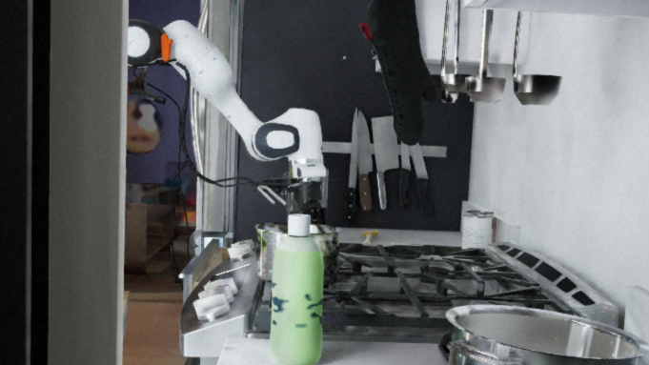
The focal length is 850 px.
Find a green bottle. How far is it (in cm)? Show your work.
Pixel: (301, 329)
Edges: (271, 290), (322, 291)
Span in pixels = √((322 − 271)² + (291 − 290)²) = 51 px
Physical span ≈ 6.9 cm
Distance from the camera = focal length × physical span / span in pixels = 850 × 6.9 / 51 = 115.0 cm
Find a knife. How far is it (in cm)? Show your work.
Pixel: (354, 150)
Edges: (349, 222), (355, 106)
Span in pixels = √((355 − 349)² + (222 − 106)²) = 116 px
Physical span ≈ 36.9 cm
Distance from the camera = focal length × physical span / span in pixels = 850 × 36.9 / 116 = 270.4 cm
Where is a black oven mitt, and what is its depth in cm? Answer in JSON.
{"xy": [395, 27], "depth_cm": 194.4}
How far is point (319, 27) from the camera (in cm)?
266.6
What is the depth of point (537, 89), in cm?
129.0
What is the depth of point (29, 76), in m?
0.54
